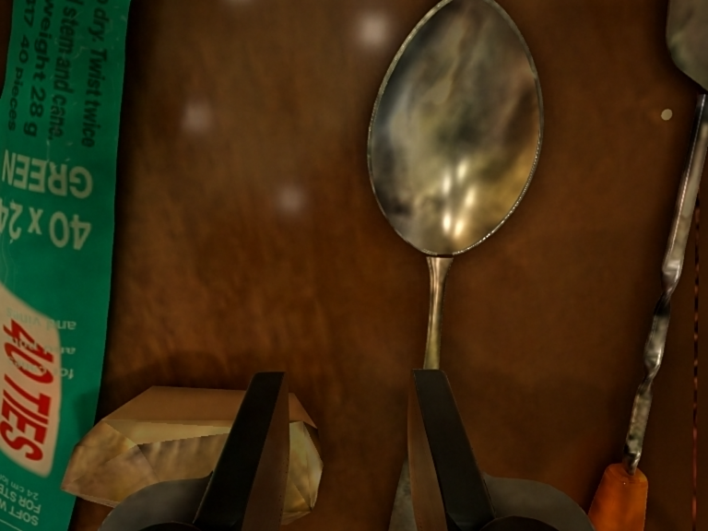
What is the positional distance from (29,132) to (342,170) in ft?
0.264

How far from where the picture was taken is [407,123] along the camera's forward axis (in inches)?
4.95

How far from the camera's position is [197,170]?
13.5 centimetres

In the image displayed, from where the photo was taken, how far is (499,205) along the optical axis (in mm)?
132

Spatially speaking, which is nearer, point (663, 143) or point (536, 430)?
point (663, 143)

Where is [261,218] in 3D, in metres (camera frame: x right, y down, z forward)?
(-0.027, -0.014, 0.139)

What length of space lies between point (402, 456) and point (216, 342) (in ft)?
0.244

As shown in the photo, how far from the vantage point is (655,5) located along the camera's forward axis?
4.91 inches

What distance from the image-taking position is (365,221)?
0.459 ft

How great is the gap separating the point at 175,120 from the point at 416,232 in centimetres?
7.4

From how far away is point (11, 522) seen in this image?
0.160 m

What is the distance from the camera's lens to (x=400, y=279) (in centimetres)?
14.5

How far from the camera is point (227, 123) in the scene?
13.2cm

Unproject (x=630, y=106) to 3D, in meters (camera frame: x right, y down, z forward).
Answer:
(0.077, -0.044, 0.132)

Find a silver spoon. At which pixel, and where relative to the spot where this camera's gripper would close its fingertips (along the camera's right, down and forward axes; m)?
[459, 121], offset (0.029, -0.069, 0.034)

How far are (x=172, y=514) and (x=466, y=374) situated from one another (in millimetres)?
112

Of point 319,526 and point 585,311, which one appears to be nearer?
point 585,311

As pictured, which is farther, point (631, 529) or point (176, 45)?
point (631, 529)
